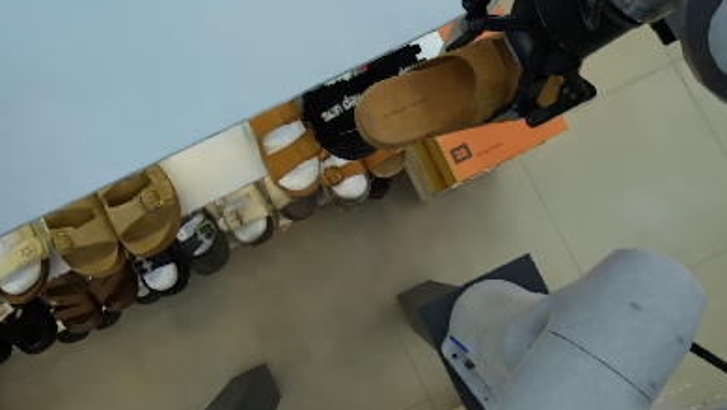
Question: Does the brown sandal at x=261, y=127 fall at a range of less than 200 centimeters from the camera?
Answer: Yes.

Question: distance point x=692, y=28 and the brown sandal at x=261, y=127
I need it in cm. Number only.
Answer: 63.2

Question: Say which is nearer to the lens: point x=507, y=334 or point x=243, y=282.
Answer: point x=507, y=334

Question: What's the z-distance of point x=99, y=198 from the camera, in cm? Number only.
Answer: 83.2

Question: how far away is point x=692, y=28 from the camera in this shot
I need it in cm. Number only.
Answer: 31.7

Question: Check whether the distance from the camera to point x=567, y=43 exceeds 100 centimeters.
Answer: No.

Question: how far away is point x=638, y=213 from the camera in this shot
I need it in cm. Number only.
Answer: 184.4

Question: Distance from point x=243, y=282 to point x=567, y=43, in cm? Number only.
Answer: 144.9

